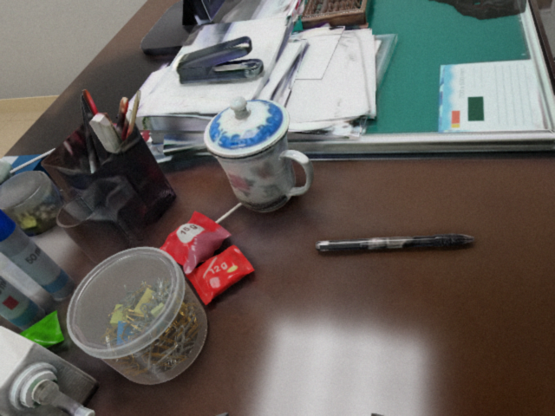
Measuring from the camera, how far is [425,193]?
44.9 cm

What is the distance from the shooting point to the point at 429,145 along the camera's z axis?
48.4 centimetres

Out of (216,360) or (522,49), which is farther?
(522,49)

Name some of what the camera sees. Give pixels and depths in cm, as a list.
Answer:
- red snack packet (234, 270): 41.9 cm
- lidded mug (249, 126): 40.7 cm
- wrapped lollipop (193, 239): 44.0 cm
- black stapler (201, 60): 54.5 cm
- clear plastic container (140, 276): 36.0 cm
- dark pen holder (137, 205): 47.8 cm

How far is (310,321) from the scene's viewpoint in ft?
1.254

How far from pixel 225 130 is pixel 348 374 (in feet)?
0.801

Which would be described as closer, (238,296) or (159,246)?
(238,296)

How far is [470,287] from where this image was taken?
370 millimetres

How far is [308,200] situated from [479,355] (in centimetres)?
22.8

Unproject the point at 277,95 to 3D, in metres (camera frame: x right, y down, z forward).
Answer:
(0.001, -0.144, 0.552)

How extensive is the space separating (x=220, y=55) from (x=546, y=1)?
142.1 centimetres

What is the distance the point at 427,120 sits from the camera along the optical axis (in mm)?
499

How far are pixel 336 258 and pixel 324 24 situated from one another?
43.0cm

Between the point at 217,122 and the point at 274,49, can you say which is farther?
the point at 274,49

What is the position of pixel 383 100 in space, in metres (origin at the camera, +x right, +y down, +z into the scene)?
(0.134, -0.135, 0.541)

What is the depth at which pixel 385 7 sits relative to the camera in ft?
2.318

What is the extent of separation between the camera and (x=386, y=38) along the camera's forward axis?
0.621 metres

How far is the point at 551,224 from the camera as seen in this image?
39.2cm
